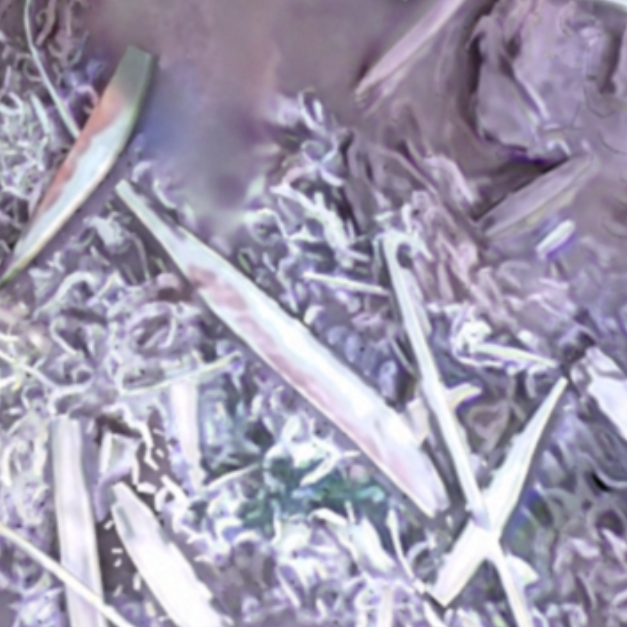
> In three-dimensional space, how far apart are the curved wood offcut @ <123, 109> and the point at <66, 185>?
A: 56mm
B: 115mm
A
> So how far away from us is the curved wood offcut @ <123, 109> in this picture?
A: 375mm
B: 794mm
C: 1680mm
A
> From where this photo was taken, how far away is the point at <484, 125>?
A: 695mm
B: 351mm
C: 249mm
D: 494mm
B
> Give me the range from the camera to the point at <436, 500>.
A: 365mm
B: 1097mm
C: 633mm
A
